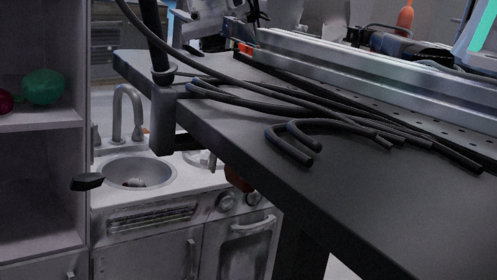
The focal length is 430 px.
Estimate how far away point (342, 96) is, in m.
0.43
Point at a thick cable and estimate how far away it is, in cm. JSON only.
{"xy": [174, 54], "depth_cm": 32.0}
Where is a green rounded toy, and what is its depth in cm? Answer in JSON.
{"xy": [40, 89], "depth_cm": 70.0}
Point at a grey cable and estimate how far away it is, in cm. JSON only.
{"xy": [375, 23], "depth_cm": 74.5}
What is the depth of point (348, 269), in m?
1.42
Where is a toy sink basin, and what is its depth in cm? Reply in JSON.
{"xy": [151, 166], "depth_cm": 97.9}
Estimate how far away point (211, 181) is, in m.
0.91
